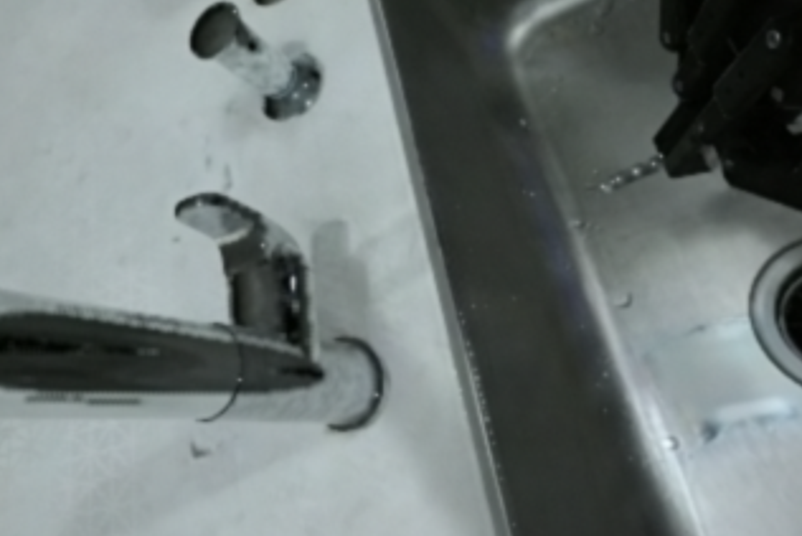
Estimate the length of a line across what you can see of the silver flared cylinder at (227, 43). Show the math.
True size: about 6.7 cm
Edge pixels: (200, 16), (276, 92)
Size in pixels = sqrt((276 - 200)^2 + (92 - 16)^2) = 107 px
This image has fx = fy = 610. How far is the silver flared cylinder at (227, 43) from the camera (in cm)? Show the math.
Depth = focal length * true size / size in pixels = 610 * 6.7 / 107 = 38.2 cm
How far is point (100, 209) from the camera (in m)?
0.502
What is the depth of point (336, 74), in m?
0.411
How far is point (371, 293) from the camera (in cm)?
34.9
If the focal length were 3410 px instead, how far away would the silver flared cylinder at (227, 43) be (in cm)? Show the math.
Depth = focal length * true size / size in pixels = 3410 * 6.7 / 107 = 213.5 cm
